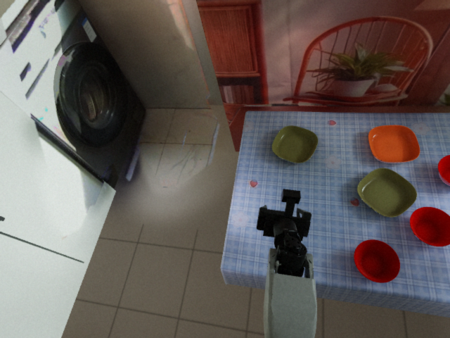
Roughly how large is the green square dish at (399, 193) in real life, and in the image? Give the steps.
True span ≈ 13.7 cm
Opposite edges: (371, 208), (402, 176)
Span in pixels = √((402 − 371)² + (208 − 176)²) = 45 px
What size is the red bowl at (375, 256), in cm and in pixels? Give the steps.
True span ≈ 10.8 cm
Opposite edges: (366, 277), (388, 244)
Span in pixels = √((388 − 366)² + (277 − 244)²) = 40 px
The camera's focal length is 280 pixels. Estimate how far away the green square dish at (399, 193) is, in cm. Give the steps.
Depth = focal length × true span ÷ span in pixels = 280 × 13.7 ÷ 45 = 85.2 cm
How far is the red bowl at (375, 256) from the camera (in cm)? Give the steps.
Depth = focal length × true span ÷ span in pixels = 280 × 10.8 ÷ 40 = 75.6 cm
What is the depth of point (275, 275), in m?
0.57
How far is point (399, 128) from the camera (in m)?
0.97
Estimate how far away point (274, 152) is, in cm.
100.6
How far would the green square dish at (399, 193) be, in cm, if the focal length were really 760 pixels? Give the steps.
Depth = focal length × true span ÷ span in pixels = 760 × 13.7 ÷ 45 = 231.4 cm
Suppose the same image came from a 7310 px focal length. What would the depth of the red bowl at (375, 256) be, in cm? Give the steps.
Depth = focal length × true span ÷ span in pixels = 7310 × 10.8 ÷ 40 = 1973.7 cm
